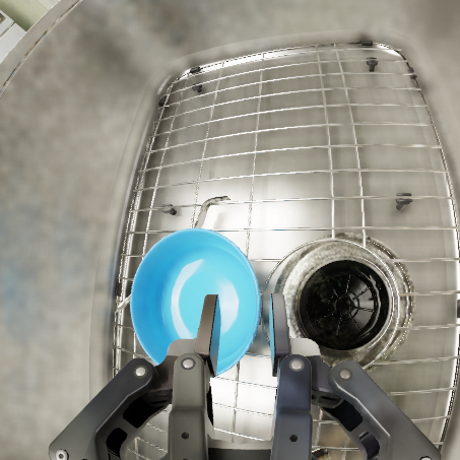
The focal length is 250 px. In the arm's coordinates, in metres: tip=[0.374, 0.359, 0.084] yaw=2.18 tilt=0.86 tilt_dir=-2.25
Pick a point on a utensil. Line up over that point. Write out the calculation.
Utensil: at (207, 202)
Where the gripper would land: (283, 305)
Gap right in the picture ≈ -0.060 m
Gap up in the picture ≈ 0.093 m
Picture right, in the arm's axes = (cos(yaw), sin(yaw)) = (cos(2.18), sin(2.18)) = (-0.572, 0.820)
Picture up, in the arm's axes = (-sin(yaw), cos(yaw)) = (-0.820, -0.572)
Move = gap right × picture right + gap up × picture up = -0.060 × (-0.572, 0.820) + 0.093 × (-0.820, -0.572) = (-0.042, -0.102) m
Target = tip + move = (0.374, 0.359) + (-0.042, -0.102) = (0.332, 0.257) m
Length of the move = √((-0.042)² + (-0.102)²) = 0.110 m
Lined up already (within 0.02 m)? 0.110 ≥ 0.02, so no
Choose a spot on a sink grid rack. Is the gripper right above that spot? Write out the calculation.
Sink grid rack: at (406, 196)
Where the gripper would land: (283, 305)
Gap right in the picture ≈ 0.118 m
Gap up in the picture ≈ 0.083 m
Picture right, in the arm's axes = (cos(yaw), sin(yaw)) = (cos(2.18), sin(2.18)) = (-0.572, 0.820)
Picture up, in the arm's axes = (-sin(yaw), cos(yaw)) = (-0.820, -0.572)
Move = gap right × picture right + gap up × picture up = 0.118 × (-0.572, 0.820) + 0.083 × (-0.820, -0.572) = (-0.136, 0.049) m
Target = tip + move = (0.374, 0.359) + (-0.136, 0.049) = (0.238, 0.408) m
Length of the move = √((-0.136)² + 0.049²) = 0.145 m
Lined up (within 0.02 m)? 0.145 ≥ 0.02, so no
